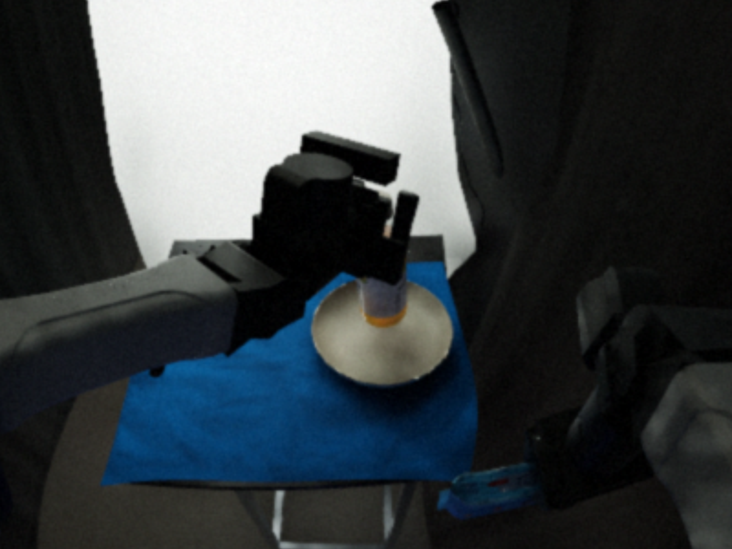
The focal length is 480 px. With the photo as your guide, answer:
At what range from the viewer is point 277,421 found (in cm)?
59.2

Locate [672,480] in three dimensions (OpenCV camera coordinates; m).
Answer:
(0.136, 0.097, 0.173)

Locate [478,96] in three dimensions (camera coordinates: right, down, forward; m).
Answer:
(0.167, -0.259, 0.657)

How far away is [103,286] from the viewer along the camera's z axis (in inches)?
10.54

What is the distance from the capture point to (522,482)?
0.39 meters

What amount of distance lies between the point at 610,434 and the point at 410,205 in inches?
11.36

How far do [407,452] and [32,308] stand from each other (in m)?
0.46

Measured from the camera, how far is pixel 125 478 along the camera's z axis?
513 millimetres

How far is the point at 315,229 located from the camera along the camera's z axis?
37.5cm

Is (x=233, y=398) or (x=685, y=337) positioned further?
(x=233, y=398)

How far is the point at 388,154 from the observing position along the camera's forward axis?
1.347ft

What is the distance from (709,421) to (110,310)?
30.5cm

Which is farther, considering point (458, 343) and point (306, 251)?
point (458, 343)

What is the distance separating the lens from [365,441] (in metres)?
0.58

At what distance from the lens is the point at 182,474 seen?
0.53 metres

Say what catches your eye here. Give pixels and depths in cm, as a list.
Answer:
- blue packet [467, 495]: 38.7 cm

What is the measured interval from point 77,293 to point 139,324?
0.140ft
